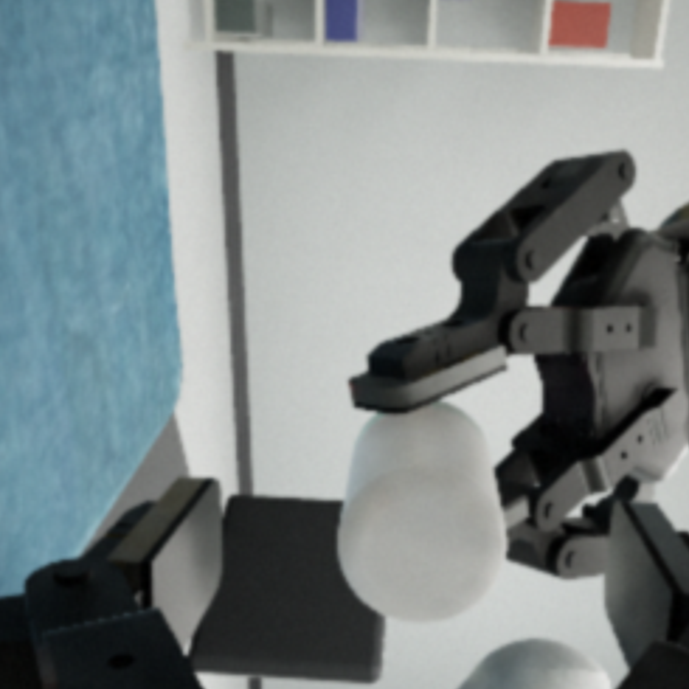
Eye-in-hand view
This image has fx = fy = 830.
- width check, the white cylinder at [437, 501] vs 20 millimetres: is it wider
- Yep.
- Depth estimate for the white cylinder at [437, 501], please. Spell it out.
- One hundred fifty-seven millimetres.
